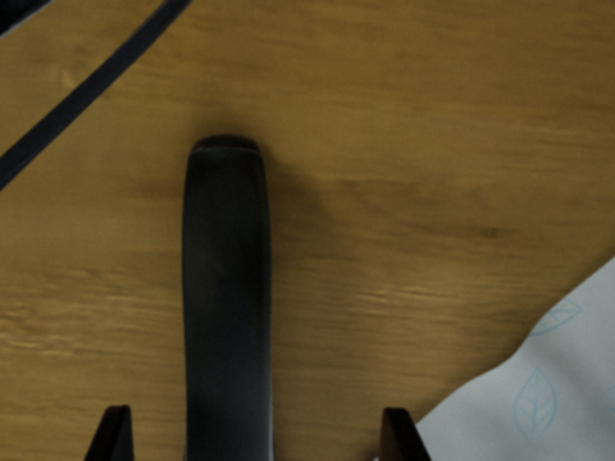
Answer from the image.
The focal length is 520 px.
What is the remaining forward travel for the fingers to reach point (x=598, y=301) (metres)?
0.069 meters in the pointing direction.
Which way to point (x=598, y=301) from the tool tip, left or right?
Right, judging by the image.
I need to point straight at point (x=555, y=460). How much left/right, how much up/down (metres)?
Translate 0.136 meters right and 0.068 meters down.
